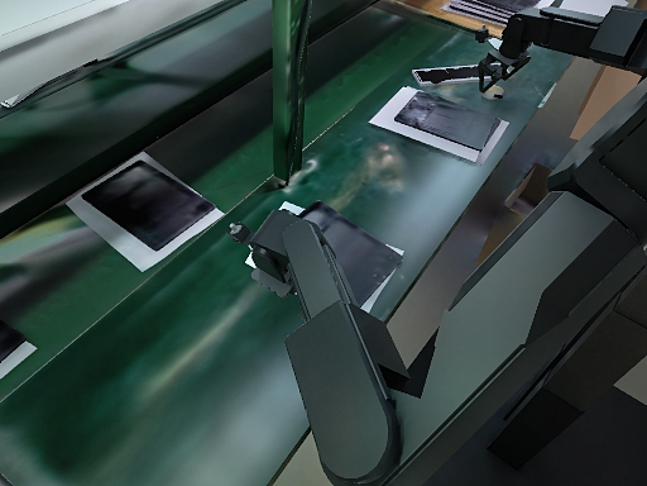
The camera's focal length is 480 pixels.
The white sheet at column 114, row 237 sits 92.9 centimetres from the camera.
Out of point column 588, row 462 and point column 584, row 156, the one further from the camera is point column 588, row 462.
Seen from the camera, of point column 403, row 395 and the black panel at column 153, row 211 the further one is the black panel at column 153, row 211.
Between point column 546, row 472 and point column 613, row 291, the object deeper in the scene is point column 546, row 472.
